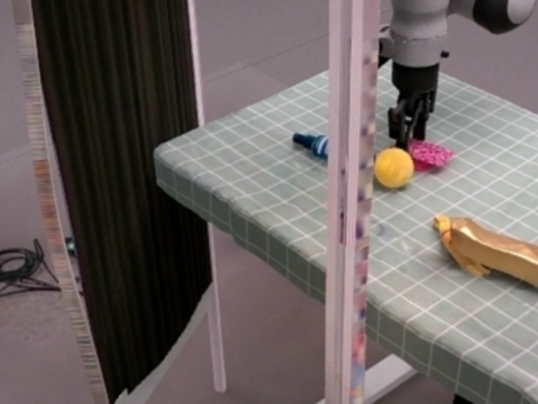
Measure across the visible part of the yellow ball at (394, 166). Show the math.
Physical size ≈ 6.1 cm
Opposite edges: (394, 149), (394, 187)
Size in the image = 187 − 149 = 38 px
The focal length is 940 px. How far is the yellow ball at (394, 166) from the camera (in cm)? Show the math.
Distance = focal length × physical size ÷ size in the image = 940 × 6.1 ÷ 38 = 150.9 cm
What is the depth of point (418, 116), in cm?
158.4
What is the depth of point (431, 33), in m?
1.420
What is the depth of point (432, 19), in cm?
140.9
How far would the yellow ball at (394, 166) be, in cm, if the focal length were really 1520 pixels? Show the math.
Distance = focal length × physical size ÷ size in the image = 1520 × 6.1 ÷ 38 = 244.0 cm
